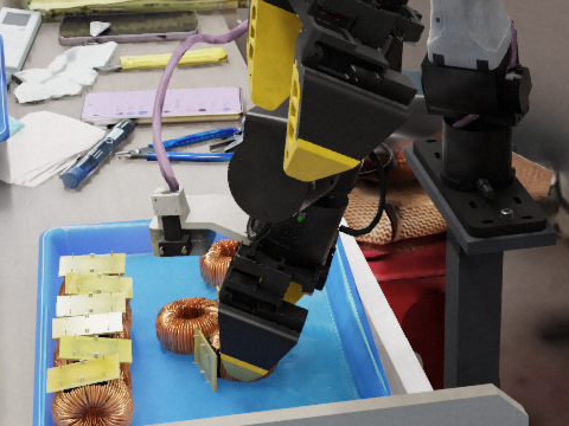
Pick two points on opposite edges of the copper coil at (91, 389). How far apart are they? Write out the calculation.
Real size: about 5.9 cm
Endpoints: (46, 389), (130, 389)
Size in the image = 130 - 46 = 84 px
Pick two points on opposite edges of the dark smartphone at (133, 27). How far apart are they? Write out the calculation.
Real size: about 15.8 cm
Endpoints: (59, 31), (197, 25)
Size in the image = sqrt((197 - 59)^2 + (31 - 25)^2) = 138 px
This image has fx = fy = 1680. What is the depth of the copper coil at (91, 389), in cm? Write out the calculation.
Distance from the camera = focal length * real size / size in the image = 1680 * 5.9 / 84 = 118.0 cm
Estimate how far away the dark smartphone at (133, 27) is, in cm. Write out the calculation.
Distance from the camera = focal length * real size / size in the image = 1680 * 15.8 / 138 = 192.3 cm
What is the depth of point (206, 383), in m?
1.238
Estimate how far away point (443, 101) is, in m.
1.455
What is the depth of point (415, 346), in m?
2.463
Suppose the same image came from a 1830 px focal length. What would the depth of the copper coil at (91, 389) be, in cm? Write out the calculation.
Distance from the camera = focal length * real size / size in the image = 1830 * 5.9 / 84 = 128.5 cm
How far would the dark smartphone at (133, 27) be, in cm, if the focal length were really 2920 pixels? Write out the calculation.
Distance from the camera = focal length * real size / size in the image = 2920 * 15.8 / 138 = 334.3 cm
